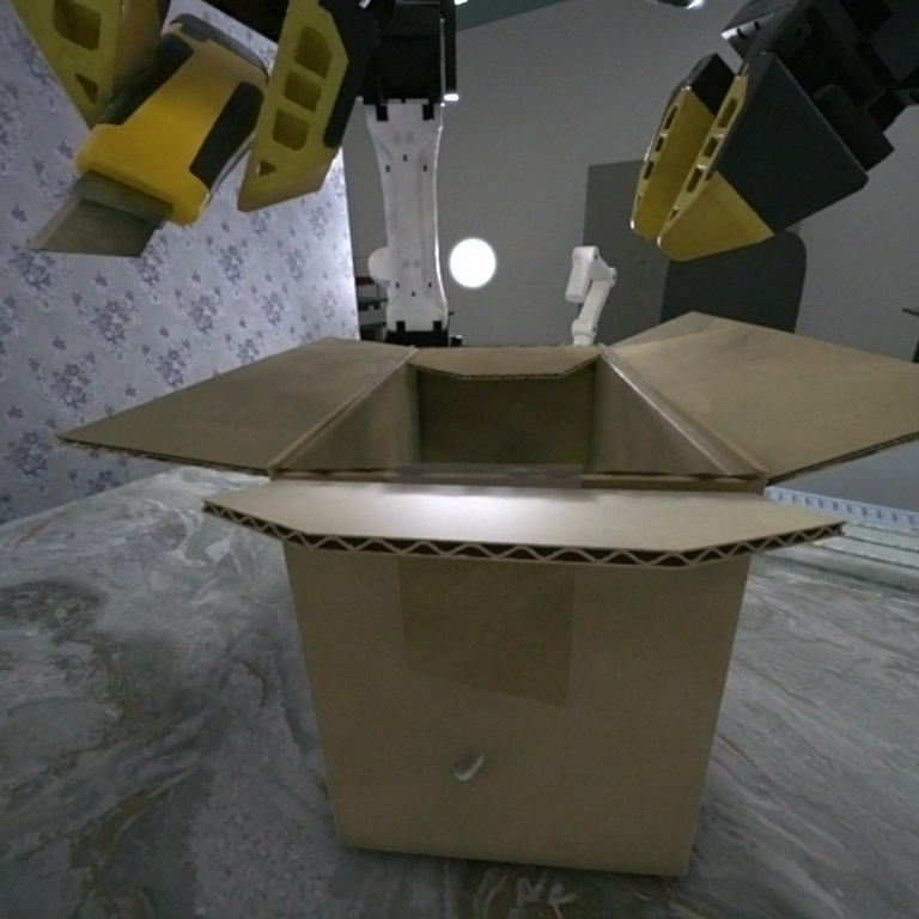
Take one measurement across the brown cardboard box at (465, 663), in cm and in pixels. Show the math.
Real span ≈ 25.9 cm
Edges: (449, 856), (494, 342)
Span in the image = √((494 - 449)² + (856 - 342)²) = 516 px
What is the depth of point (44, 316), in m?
0.530
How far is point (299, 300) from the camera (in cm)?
80.5
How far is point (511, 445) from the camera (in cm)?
36.4
